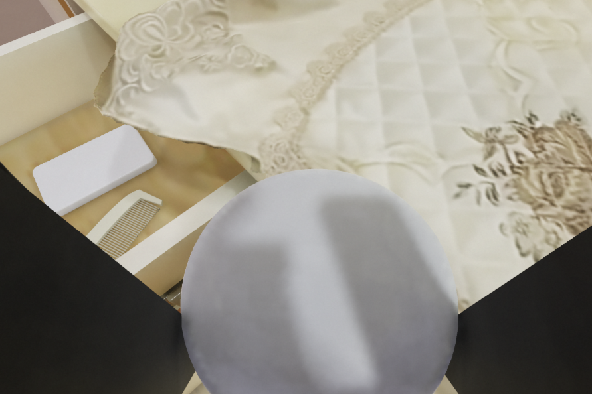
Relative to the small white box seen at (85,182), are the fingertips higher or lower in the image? In the image, the fingertips appear lower than the small white box seen at (85,182).
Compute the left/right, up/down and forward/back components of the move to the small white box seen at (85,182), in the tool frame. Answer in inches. Move 9.2 inches to the left, 1.9 inches up and 8.9 inches forward.
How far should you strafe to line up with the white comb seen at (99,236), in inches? I'd say 8.0 inches to the left.
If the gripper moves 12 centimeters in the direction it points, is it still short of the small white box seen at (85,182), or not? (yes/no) Yes
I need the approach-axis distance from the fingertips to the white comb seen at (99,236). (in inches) Roughly 7.8 inches ahead of the tips.
